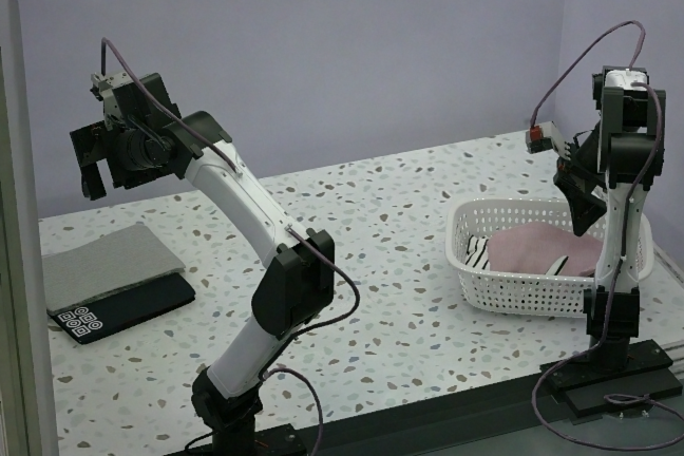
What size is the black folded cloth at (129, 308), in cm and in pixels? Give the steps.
Physical size ≈ 22.5 cm
Endpoints: (63, 329), (192, 289)
Apparent size = √((192 − 63)² + (329 − 289)²) = 135 px
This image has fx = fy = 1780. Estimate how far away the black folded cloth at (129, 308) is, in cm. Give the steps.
Distance from the camera = focal length × physical size ÷ apparent size = 1780 × 22.5 ÷ 135 = 296.7 cm
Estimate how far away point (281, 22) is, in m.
3.125
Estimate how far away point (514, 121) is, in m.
3.434
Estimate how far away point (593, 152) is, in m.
2.847
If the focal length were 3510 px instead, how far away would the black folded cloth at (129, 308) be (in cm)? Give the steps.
Distance from the camera = focal length × physical size ÷ apparent size = 3510 × 22.5 ÷ 135 = 585.0 cm
